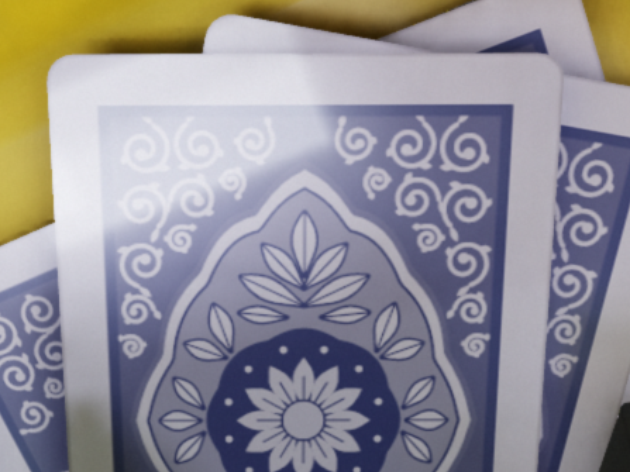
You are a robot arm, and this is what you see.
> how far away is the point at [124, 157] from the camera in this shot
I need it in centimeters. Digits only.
10.2
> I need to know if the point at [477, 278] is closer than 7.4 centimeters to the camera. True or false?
false
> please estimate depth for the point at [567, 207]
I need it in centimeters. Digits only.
10.9
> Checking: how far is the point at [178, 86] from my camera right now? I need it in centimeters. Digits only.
10.1
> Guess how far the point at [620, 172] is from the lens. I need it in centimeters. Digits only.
10.8
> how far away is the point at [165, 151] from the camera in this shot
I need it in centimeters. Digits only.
10.3
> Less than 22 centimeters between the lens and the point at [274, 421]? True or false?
true
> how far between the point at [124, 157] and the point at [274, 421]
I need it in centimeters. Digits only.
3.6
